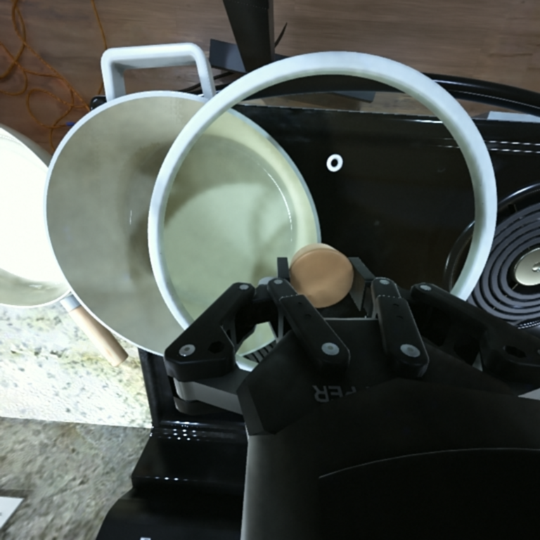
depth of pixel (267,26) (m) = 0.585
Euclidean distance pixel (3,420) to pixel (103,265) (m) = 0.684
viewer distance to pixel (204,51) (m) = 0.961
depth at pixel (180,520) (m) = 0.347
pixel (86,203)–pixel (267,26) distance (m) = 0.672
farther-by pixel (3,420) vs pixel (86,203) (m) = 0.345
